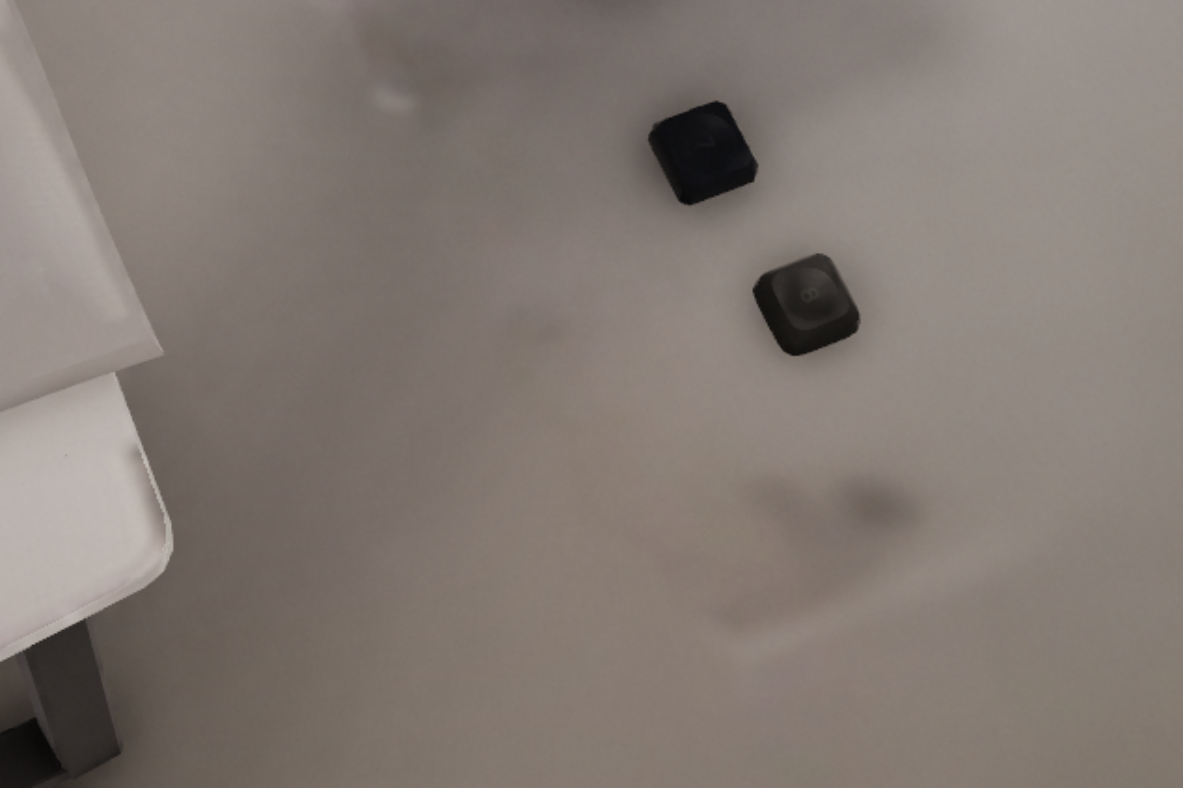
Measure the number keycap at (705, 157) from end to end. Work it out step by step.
Physical span ≈ 1.9 cm
Edges: (682, 111), (723, 193)
Span in pixels = √((723 - 682)² + (193 - 111)²) = 92 px
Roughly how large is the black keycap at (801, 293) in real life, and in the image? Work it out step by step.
Physical span ≈ 1.8 cm
Edges: (786, 263), (826, 344)
Span in pixels = √((826 - 786)² + (344 - 263)²) = 90 px
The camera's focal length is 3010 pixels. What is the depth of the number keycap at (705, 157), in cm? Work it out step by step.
Depth = focal length · physical span / span in pixels = 3010 · 1.9 / 92 = 62.2 cm
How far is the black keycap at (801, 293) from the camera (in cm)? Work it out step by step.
Depth = focal length · physical span / span in pixels = 3010 · 1.8 / 90 = 60.2 cm
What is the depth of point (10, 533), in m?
0.42
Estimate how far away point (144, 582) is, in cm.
41.5
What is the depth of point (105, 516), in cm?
41.6
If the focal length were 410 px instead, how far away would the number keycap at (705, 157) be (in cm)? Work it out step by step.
Depth = focal length · physical span / span in pixels = 410 · 1.9 / 92 = 8.5 cm
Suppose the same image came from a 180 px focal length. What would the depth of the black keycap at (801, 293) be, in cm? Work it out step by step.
Depth = focal length · physical span / span in pixels = 180 · 1.8 / 90 = 3.6 cm
